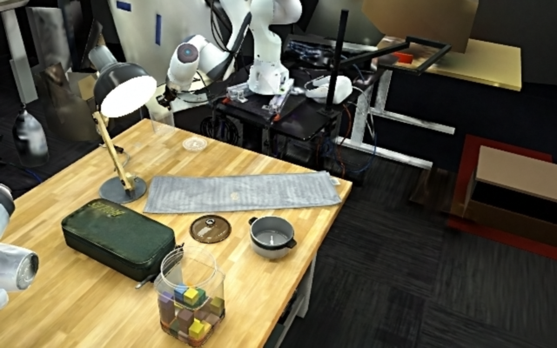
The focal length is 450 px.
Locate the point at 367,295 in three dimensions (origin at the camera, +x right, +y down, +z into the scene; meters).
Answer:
(0.423, 0.575, 2.138)

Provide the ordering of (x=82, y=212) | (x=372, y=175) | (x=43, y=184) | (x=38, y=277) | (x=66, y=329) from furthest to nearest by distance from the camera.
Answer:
(x=372, y=175) → (x=43, y=184) → (x=82, y=212) → (x=38, y=277) → (x=66, y=329)

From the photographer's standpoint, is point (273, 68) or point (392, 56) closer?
point (273, 68)

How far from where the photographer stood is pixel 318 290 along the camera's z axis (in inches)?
84.41

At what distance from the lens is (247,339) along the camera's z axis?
3.462 ft

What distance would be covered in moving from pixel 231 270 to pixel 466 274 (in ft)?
5.05

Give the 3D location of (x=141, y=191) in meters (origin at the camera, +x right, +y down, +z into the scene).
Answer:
(-0.446, 0.058, 1.469)

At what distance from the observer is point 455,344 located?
1.95 metres

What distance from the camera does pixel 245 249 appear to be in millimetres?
1297

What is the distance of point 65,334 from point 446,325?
1620 millimetres

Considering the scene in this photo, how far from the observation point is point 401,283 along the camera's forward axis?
221.5 centimetres

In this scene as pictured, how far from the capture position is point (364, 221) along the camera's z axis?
2.58 meters

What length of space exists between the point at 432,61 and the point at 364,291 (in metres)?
1.10

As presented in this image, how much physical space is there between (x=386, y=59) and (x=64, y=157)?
2095mm

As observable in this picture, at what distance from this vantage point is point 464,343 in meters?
1.96

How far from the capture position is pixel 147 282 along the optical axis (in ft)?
3.85

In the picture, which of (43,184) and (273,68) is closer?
(43,184)
